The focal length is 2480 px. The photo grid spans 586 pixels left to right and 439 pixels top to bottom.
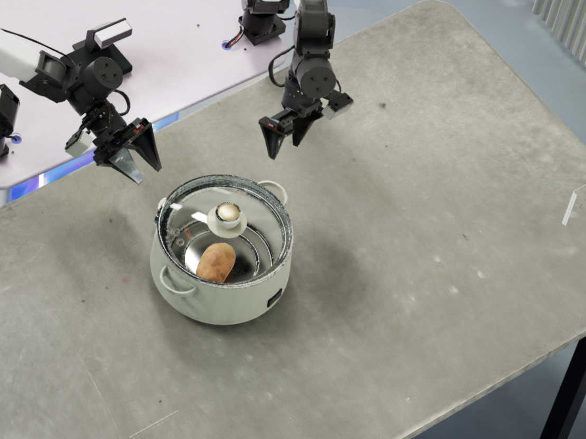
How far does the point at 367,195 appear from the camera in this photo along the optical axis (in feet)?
15.013

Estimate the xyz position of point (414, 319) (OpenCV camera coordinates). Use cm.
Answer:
(21.7, 17.9, 442.6)

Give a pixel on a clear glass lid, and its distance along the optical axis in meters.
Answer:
(233,223), 4.268 meters

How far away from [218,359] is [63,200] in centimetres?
42.9

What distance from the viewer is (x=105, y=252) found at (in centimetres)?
442.7

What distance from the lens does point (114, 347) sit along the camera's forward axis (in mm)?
4311

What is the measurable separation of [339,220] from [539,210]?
14.95 inches

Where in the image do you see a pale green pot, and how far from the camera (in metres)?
(213, 311), 4.303 metres

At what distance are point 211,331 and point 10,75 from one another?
568 mm

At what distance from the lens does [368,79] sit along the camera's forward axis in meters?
4.741

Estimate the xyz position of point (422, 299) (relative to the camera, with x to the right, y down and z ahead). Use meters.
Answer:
(0.232, 0.143, 4.455)

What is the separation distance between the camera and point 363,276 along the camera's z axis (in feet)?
14.658

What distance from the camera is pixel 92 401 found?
424.1cm

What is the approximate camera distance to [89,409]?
423.1 centimetres

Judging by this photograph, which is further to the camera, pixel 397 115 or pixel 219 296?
pixel 397 115

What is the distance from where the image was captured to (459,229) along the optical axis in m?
4.557

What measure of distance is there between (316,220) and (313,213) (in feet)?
0.050
